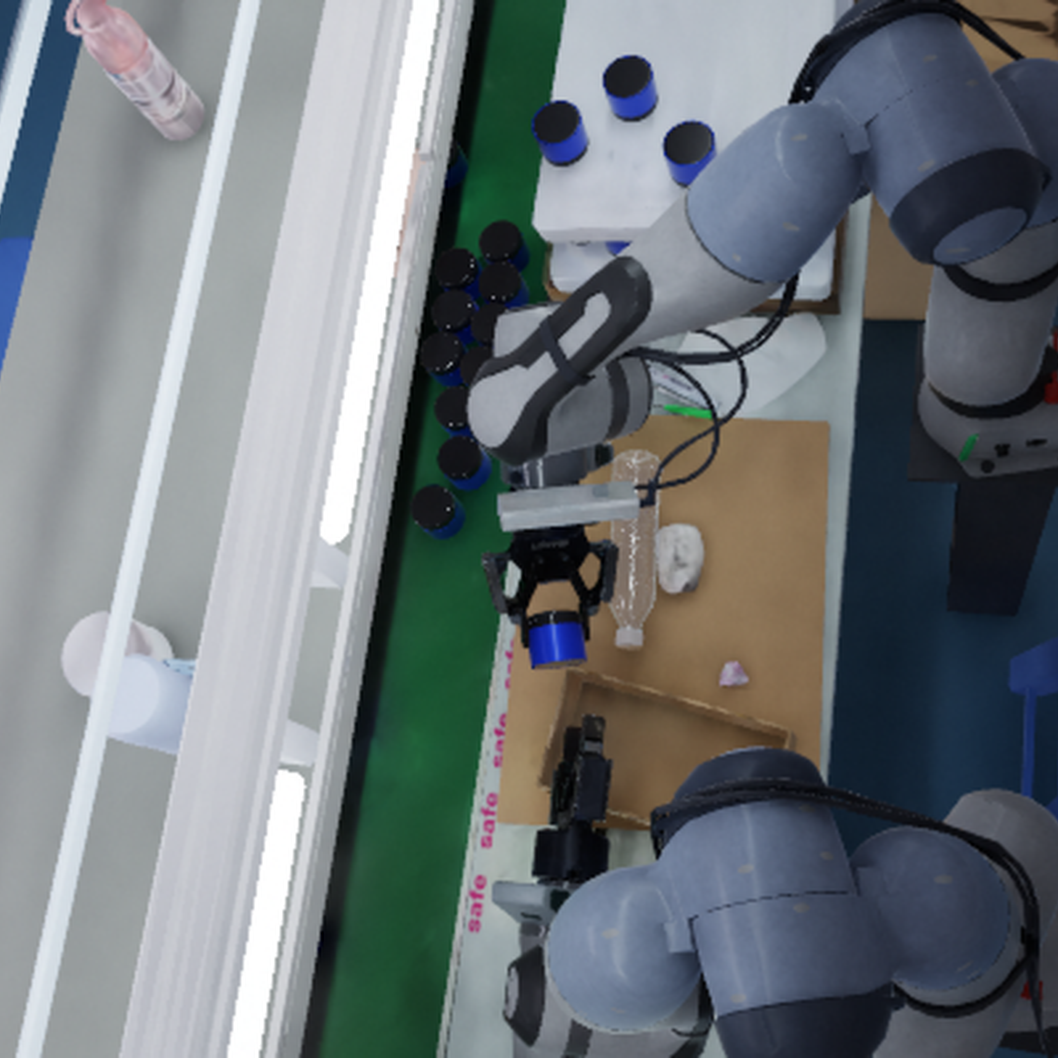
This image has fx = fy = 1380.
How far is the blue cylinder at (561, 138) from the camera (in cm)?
158.9
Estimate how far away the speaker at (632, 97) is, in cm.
154.2
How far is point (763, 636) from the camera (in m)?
1.620
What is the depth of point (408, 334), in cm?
138.2
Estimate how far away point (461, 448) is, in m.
1.764
